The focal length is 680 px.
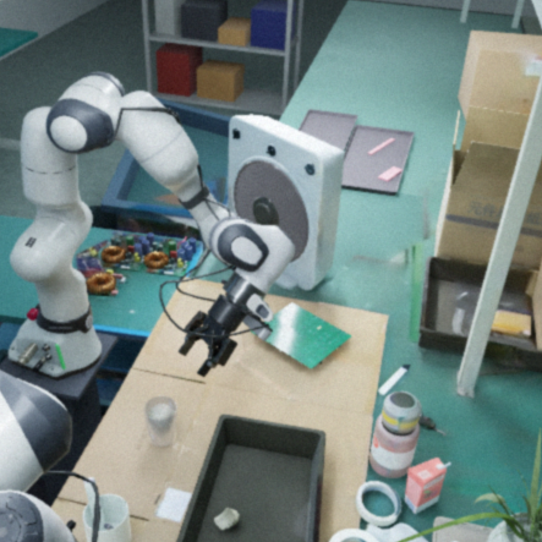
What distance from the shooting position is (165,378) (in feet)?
5.52

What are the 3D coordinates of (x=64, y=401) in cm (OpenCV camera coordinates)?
(-51.5, 32.6, 169.5)

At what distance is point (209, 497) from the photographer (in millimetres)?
1396

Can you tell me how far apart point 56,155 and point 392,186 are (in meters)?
1.52

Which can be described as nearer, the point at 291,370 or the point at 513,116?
the point at 291,370

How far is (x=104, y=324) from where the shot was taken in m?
2.03

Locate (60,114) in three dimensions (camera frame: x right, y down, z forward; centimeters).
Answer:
(-37.8, -28.1, 122.4)

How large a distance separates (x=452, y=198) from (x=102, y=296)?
1.11m

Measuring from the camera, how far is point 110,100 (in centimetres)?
129.6

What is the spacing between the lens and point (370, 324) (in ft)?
6.20

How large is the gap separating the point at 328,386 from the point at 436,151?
153.4 centimetres

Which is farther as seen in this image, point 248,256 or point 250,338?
point 250,338

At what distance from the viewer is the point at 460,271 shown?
6.747ft

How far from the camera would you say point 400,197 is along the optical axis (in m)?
2.52

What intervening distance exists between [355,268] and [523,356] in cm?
58.8

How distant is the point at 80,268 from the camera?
226.4 cm

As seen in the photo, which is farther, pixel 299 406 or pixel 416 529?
pixel 299 406
